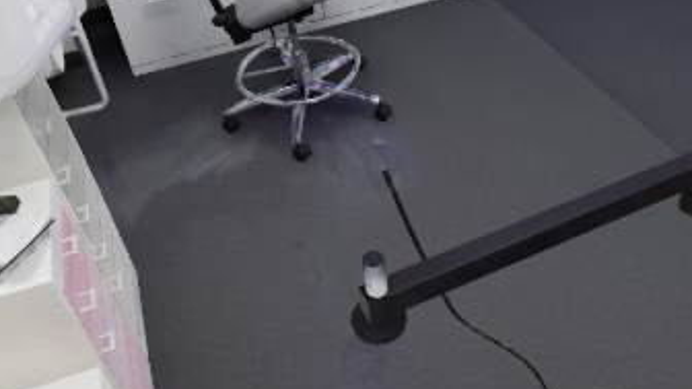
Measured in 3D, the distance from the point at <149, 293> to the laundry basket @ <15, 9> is 1.07 m.
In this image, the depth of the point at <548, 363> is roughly 1.72 m.
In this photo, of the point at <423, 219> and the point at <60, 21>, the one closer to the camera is the point at <60, 21>.
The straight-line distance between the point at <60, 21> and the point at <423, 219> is 1.22 m.
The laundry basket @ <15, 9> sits 1.19 m from the camera.
